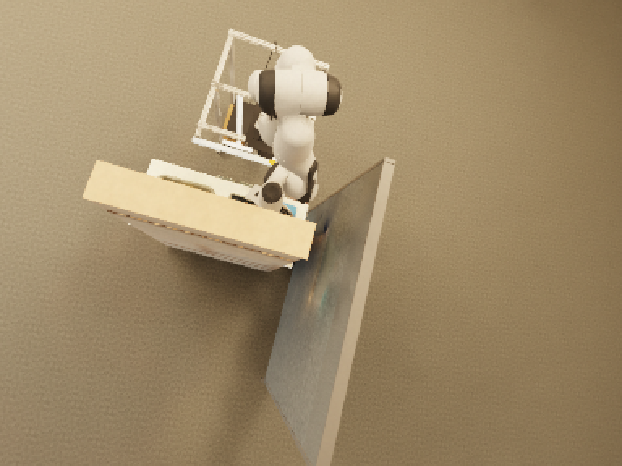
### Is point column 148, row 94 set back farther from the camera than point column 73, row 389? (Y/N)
Y

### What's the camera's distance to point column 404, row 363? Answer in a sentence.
The distance between the camera and point column 404, row 363 comes out to 2.23 meters.

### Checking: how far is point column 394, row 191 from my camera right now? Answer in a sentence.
The picture puts point column 394, row 191 at a depth of 2.39 meters.

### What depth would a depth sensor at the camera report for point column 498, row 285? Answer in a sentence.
Looking through the camera, point column 498, row 285 is about 2.44 meters away.

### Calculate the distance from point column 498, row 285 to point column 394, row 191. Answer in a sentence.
Going straight from point column 498, row 285 to point column 394, row 191 covers 0.96 meters.

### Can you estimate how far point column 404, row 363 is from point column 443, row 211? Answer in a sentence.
A straight line from point column 443, row 211 to point column 404, row 363 would be 1.03 meters long.

